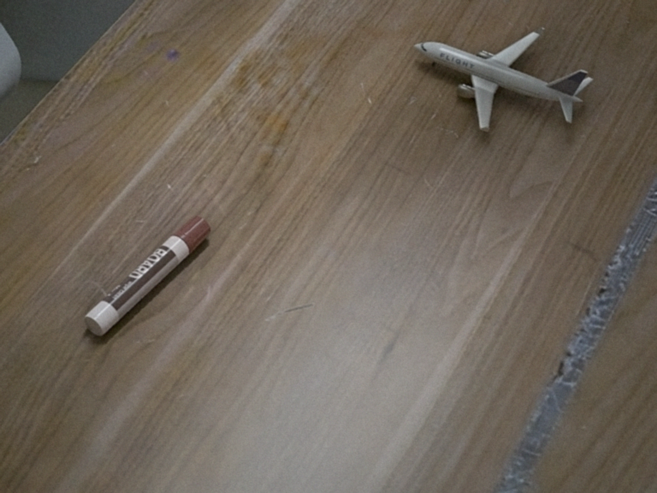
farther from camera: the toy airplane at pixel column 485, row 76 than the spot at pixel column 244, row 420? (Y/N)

Y

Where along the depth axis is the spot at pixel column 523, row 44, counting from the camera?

1.41 meters

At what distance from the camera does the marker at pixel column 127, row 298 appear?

1.22 meters

